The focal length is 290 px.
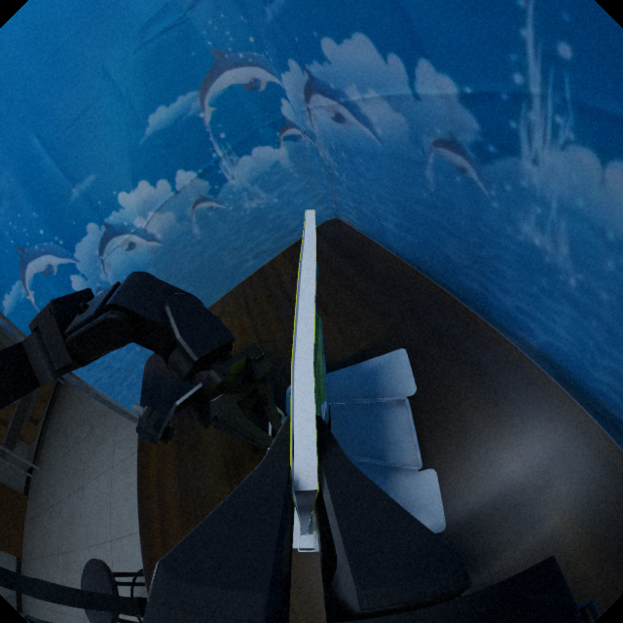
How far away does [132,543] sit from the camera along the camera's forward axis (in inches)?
42.54

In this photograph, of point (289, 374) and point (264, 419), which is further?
point (289, 374)

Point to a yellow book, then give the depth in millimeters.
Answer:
(304,419), 77 millimeters

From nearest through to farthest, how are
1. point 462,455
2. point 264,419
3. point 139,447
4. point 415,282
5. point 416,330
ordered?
point 462,455 → point 264,419 → point 416,330 → point 415,282 → point 139,447

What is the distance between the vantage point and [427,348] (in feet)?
1.03

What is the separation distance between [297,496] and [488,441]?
231 millimetres

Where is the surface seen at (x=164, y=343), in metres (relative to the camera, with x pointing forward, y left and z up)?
(0.284, 0.159, -0.034)

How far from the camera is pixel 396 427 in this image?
0.887ft

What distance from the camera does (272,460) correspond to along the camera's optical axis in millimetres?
68

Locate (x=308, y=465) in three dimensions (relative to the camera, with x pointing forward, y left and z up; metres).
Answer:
(0.066, 0.001, -0.039)

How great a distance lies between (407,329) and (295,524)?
0.853 ft

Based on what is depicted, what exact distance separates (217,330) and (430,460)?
247mm

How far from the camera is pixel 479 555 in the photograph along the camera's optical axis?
150mm

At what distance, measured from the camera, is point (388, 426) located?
275 mm

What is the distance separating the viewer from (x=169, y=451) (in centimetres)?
40.3

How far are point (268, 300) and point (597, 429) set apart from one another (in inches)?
20.77

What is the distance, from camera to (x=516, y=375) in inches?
9.29

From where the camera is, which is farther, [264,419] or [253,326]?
[253,326]
